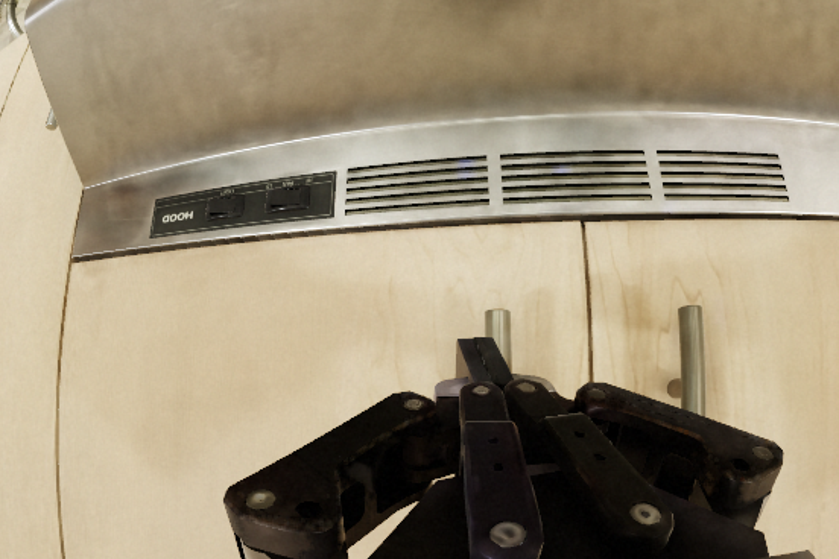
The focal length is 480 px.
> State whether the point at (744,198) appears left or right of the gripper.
right
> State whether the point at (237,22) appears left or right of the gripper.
left
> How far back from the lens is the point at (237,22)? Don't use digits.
twenty-two centimetres
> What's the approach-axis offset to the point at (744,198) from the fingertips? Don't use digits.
six centimetres
